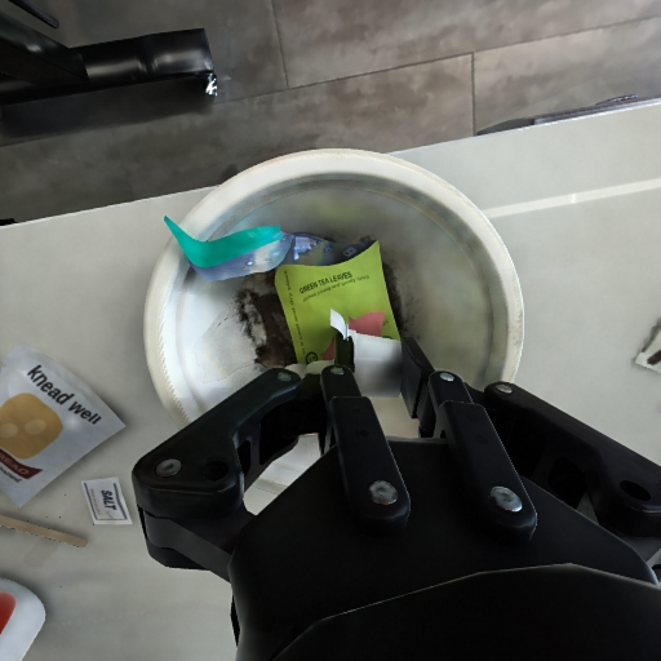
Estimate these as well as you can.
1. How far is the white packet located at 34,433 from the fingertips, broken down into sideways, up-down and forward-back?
left: 7.6 in, down: 2.4 in, forward: 0.7 in
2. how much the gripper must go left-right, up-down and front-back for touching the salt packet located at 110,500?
left: 6.5 in, down: 4.7 in, forward: 1.0 in
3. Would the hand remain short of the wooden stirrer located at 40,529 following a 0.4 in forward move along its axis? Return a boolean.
true
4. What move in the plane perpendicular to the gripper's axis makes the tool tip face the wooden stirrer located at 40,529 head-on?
left: 8.5 in, down: 5.6 in
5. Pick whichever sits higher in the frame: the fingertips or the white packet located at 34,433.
the fingertips
